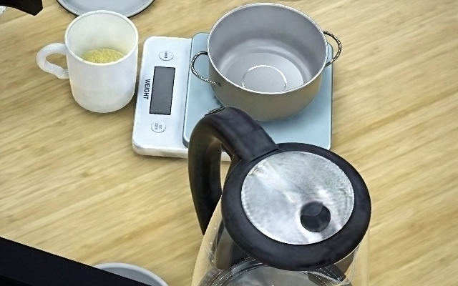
Say the depth of the grey pot at (243, 56). [meters] Tell me briefly.

That's 1.53 meters.

Measure the width of the white mug at (109, 28) from the image. [meters] Tell me briefly.

Best guess: 0.10 meters.

I want to know how far the white mug at (109, 28) is from the camera. [meters] Tell me briefly.

Approximately 1.50 meters.

Depth of the glass kettle at (297, 201) from the viewer? [meters] Tell me briefly.

That's 1.16 meters.

